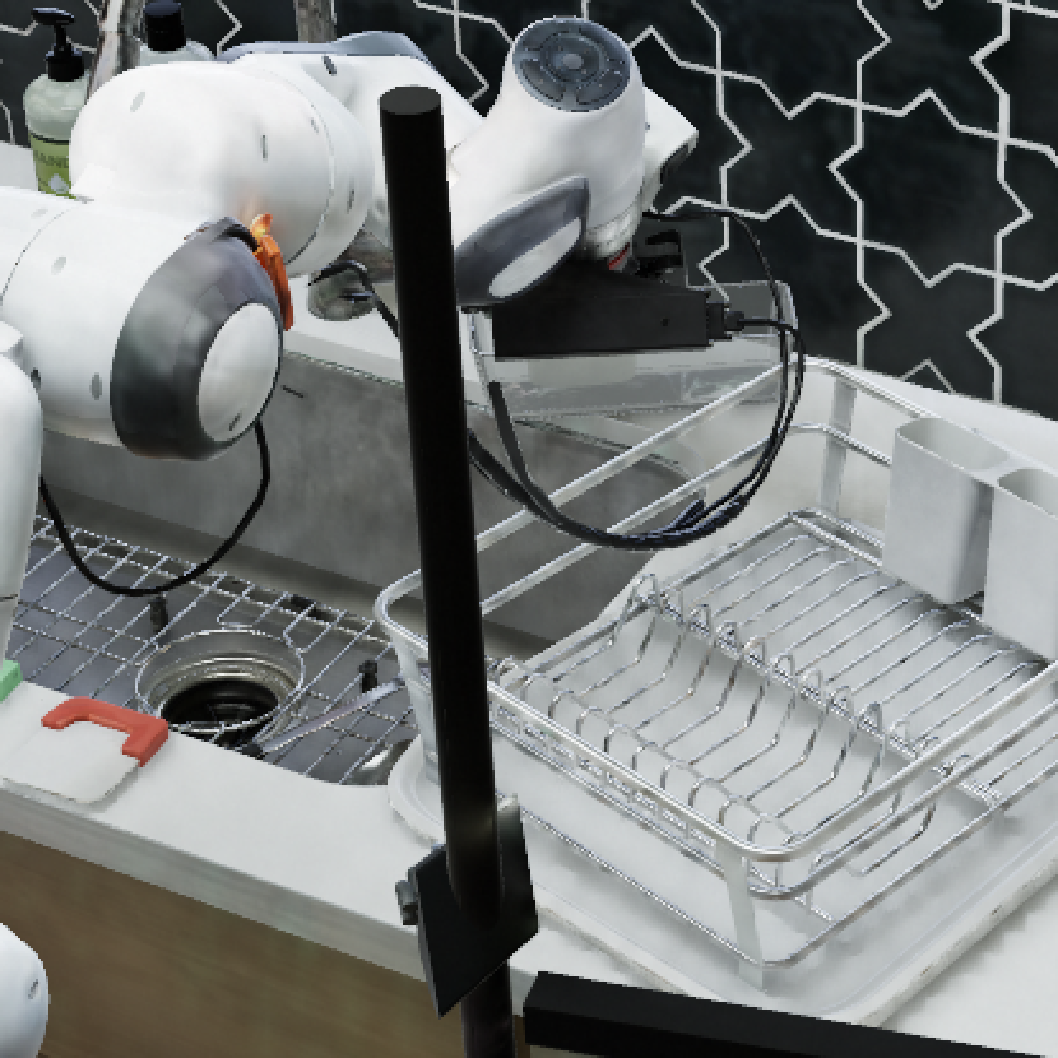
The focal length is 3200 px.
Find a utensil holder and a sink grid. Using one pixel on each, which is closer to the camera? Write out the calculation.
Utensil holder: at (1051, 577), depth ≈ 191.4 cm
Sink grid: at (159, 610), depth ≈ 242.0 cm
Comparison: 191.4 < 242.0
Answer: utensil holder
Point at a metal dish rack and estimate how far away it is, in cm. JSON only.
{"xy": [840, 424], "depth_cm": 206.3}
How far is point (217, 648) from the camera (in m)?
2.421
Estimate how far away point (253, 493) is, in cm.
242.9
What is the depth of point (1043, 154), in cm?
212.1
